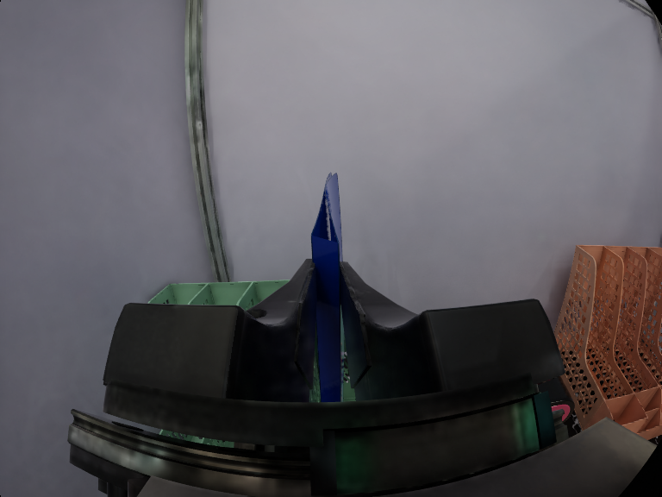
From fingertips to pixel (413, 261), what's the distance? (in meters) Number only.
0.440
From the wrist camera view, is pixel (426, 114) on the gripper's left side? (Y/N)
N.
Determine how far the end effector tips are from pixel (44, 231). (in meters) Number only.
0.330
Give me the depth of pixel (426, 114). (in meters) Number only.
0.454
